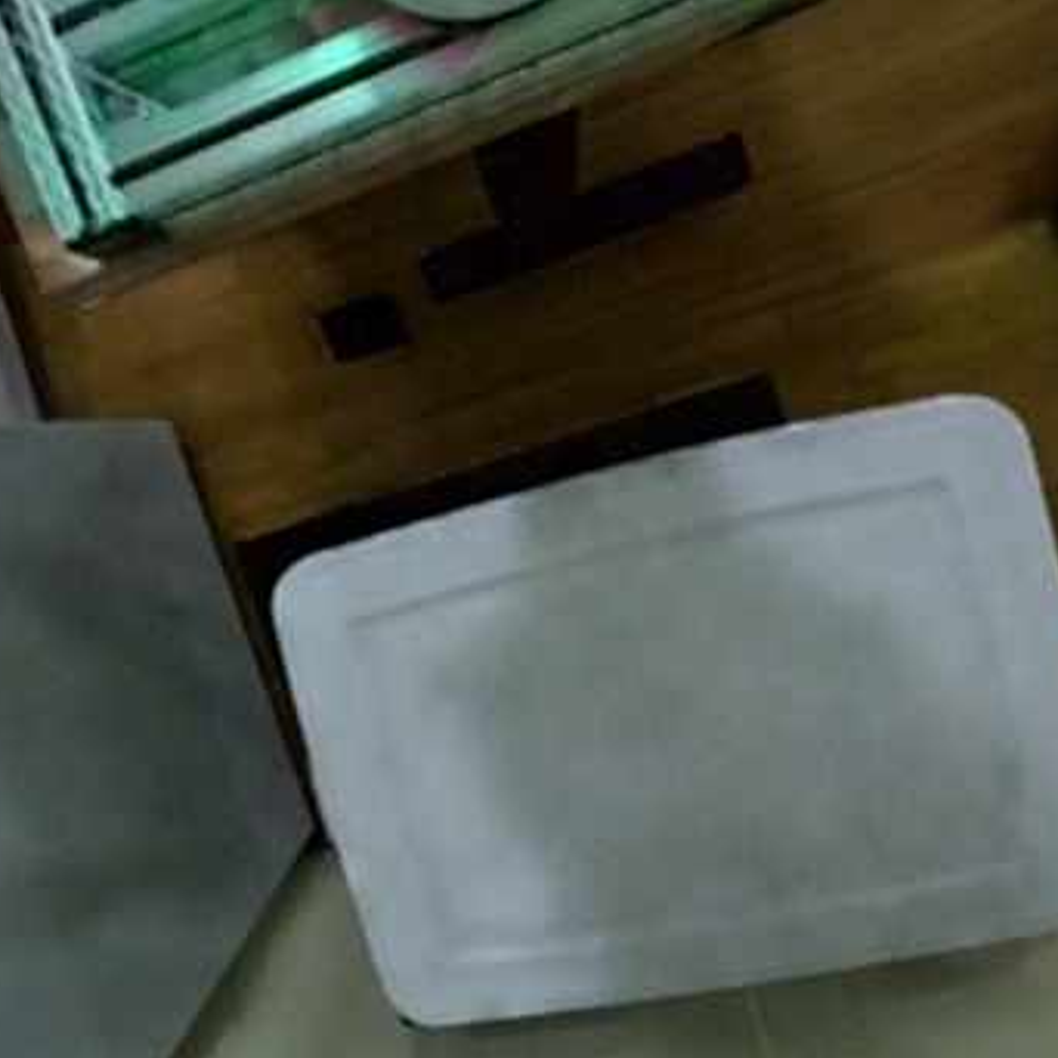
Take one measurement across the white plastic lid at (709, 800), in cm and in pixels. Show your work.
Real size ≈ 41.8 cm
Endpoints: (641, 461), (746, 983)
Size in pixels = √((746 - 641)² + (983 - 461)²) = 532 px
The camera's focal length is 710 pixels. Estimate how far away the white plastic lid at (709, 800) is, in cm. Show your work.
Distance from the camera = focal length · real size / size in pixels = 710 · 41.8 / 532 = 55.8 cm
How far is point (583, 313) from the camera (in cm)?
109.2
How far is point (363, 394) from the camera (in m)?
1.142
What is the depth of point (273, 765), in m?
1.126
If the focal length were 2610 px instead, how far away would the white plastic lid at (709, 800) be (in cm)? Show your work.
Distance from the camera = focal length · real size / size in pixels = 2610 · 41.8 / 532 = 205.1 cm
